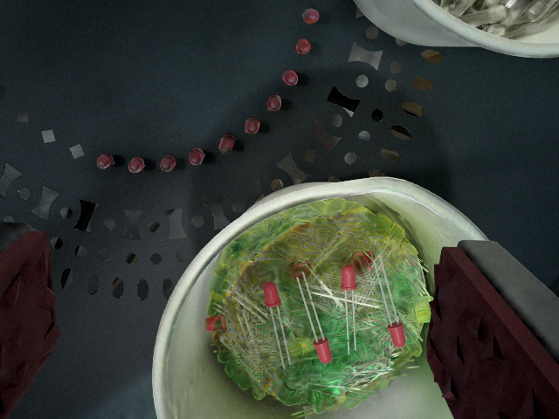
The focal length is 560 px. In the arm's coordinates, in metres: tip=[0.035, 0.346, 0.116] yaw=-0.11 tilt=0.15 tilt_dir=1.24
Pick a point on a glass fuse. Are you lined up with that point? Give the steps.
Glass fuse: pixel (541, 4)
Spot straight below the gripper: (248, 169)
Gap right in the image ≈ 0.095 m
Gap up in the image ≈ 0.063 m
Image right, in the arm's axes = (cos(yaw), sin(yaw)) = (cos(-0.11), sin(-0.11)) = (0.994, -0.110)
Image up, in the arm's axes = (-sin(yaw), cos(yaw)) = (0.110, 0.994)
Move = gap right × image right + gap up × image up = 0.095 × (0.994, -0.110) + 0.063 × (0.110, 0.994) = (0.101, 0.052) m
New position = tip + move = (0.035, 0.346) + (0.101, 0.052) = (0.136, 0.398) m
Length of the move = √(0.101² + 0.052²) = 0.114 m
Lined up (within 0.02 m)? 0.114 ≥ 0.02, so no
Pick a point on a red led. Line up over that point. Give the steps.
Red led: pixel (272, 294)
Spot straight below the gripper: (248, 169)
Gap right in the image ≈ 0.010 m
Gap up in the image ≈ -0.039 m
Image right, in the arm's axes = (cos(yaw), sin(yaw)) = (cos(-0.11), sin(-0.11)) = (0.994, -0.110)
Image up, in the arm's axes = (-sin(yaw), cos(yaw)) = (0.110, 0.994)
Move = gap right × image right + gap up × image up = 0.010 × (0.994, -0.110) + (-0.039) × (0.110, 0.994) = (0.006, -0.040) m
New position = tip + move = (0.035, 0.346) + (0.006, -0.040) = (0.041, 0.306) m
Length of the move = √(0.006² + (-0.040)²) = 0.040 m
Lined up before the move (within 0.02 m)? 0.040 ≥ 0.02, so no
